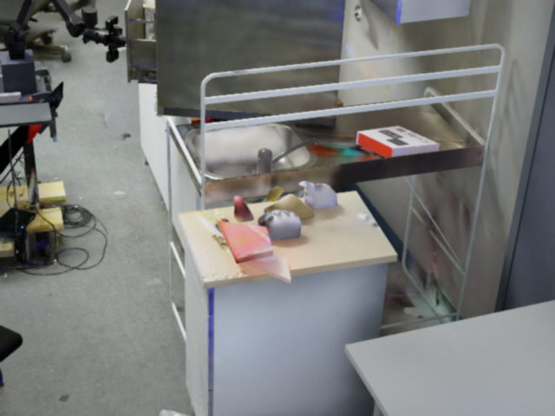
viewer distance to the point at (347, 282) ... 11.2 ft
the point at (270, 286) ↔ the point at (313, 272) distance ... 0.5 ft
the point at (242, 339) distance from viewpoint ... 11.2 ft
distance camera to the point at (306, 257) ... 11.0 ft
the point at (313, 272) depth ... 10.9 ft
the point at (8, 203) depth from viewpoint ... 15.8 ft
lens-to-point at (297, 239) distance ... 11.3 ft
